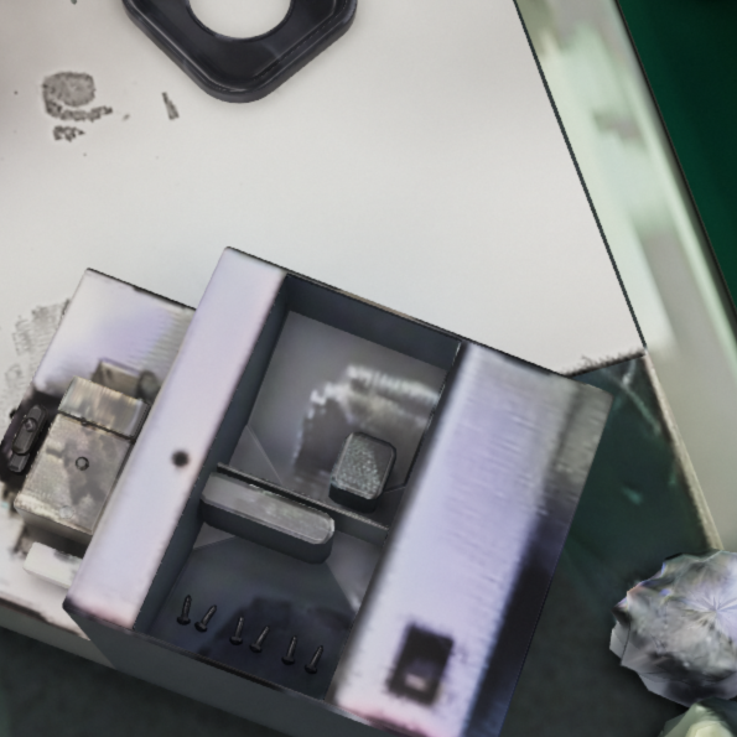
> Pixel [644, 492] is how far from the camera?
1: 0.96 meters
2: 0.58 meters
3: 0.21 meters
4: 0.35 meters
2
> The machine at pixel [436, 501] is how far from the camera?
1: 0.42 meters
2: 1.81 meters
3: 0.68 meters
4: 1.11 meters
1
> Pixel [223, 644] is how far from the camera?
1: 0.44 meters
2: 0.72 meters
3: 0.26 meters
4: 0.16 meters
1
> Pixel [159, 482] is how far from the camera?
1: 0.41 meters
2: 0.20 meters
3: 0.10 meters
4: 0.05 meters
1
